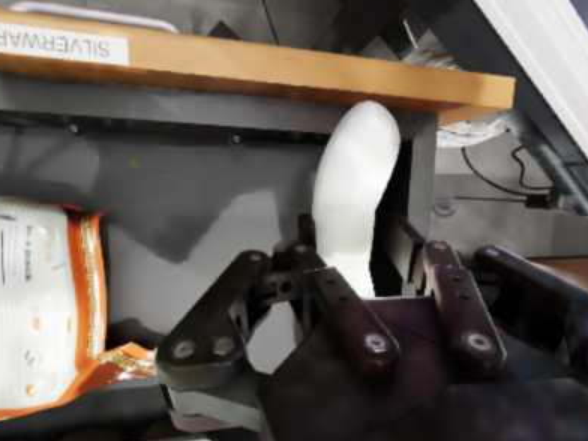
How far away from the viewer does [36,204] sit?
18.1 cm

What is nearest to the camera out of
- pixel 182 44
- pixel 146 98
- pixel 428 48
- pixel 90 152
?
pixel 182 44

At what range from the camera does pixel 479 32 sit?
221mm

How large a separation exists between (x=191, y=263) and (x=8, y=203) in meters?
0.114

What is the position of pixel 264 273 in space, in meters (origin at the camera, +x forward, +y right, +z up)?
(0.115, -0.011, -0.020)

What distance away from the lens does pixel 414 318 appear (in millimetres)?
90

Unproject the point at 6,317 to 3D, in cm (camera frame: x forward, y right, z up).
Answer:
(17.8, -17.0, -5.8)

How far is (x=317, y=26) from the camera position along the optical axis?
1.028 m

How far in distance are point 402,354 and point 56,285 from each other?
0.640ft

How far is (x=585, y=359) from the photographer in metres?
0.081

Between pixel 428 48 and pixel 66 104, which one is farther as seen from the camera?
pixel 428 48

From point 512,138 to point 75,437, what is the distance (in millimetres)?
1563

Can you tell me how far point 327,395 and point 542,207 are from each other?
0.401 meters

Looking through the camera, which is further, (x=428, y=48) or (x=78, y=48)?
(x=428, y=48)

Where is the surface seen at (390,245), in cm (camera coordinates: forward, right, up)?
(16.2, 5.2, -1.4)

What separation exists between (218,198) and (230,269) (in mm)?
135

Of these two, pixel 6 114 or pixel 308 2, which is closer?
pixel 6 114

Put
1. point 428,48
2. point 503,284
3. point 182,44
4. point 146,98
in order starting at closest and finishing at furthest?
point 503,284 → point 182,44 → point 146,98 → point 428,48

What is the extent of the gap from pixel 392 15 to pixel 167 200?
0.380 m

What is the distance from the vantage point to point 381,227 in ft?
0.843

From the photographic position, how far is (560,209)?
304mm

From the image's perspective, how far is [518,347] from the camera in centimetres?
8.2

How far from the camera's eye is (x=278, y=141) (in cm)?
23.9
